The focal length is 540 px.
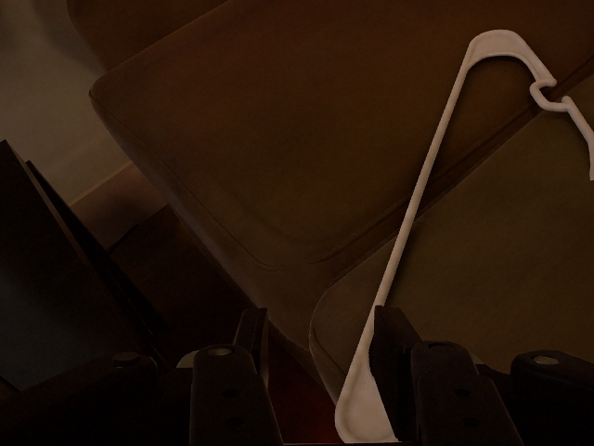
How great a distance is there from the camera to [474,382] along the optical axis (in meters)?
0.083

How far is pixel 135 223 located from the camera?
1334 mm

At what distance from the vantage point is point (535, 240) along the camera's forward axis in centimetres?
33.7

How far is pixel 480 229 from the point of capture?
362mm

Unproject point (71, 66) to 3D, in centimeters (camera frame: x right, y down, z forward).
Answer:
(-48.8, -33.9, 117.6)

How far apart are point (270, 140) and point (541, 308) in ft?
0.946

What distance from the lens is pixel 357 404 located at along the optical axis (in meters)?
0.308

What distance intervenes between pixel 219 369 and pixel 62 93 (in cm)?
123.6

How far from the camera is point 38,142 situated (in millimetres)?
1197

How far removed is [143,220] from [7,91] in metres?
0.408

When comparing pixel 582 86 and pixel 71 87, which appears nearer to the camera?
pixel 582 86

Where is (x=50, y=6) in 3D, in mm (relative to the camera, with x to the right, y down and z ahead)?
(-504, -441, 1109)

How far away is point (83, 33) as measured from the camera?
895 mm

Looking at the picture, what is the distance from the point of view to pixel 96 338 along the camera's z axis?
1.403ft

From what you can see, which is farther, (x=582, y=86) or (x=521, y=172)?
(x=582, y=86)

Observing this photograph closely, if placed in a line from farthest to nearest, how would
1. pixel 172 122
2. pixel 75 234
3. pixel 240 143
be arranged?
pixel 75 234 > pixel 172 122 > pixel 240 143

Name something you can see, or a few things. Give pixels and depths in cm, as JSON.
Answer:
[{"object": "white hanger", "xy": [359, 422], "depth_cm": 30.1}]

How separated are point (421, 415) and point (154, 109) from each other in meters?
0.638
